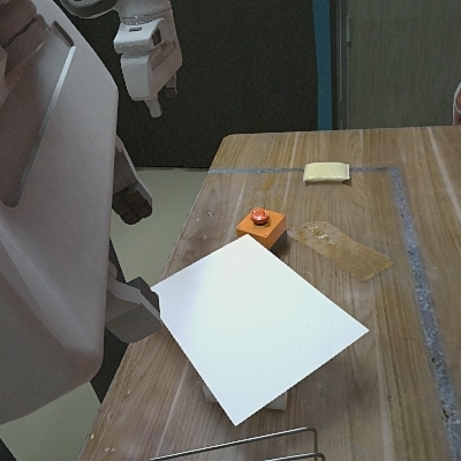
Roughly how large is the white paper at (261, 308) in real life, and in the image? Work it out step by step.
Real span ≈ 21.4 cm
Opposite edges: (189, 359), (304, 279)
Span in the image = √((304 - 189)² + (359 - 279)²) = 140 px
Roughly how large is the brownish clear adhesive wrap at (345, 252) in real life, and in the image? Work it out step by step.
Real span ≈ 18.8 cm
Opposite edges: (300, 226), (380, 272)
Span in the image = √((380 - 300)² + (272 - 226)²) = 92 px
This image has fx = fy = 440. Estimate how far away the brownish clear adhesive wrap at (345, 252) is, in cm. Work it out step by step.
Distance from the camera = focal length × real span / span in the image = 440 × 18.8 / 92 = 89.9 cm
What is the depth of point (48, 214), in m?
0.118
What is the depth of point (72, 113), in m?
0.171
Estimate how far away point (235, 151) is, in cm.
126.0
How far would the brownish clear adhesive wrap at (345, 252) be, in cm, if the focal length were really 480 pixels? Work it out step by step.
Distance from the camera = focal length × real span / span in the image = 480 × 18.8 / 92 = 98.1 cm
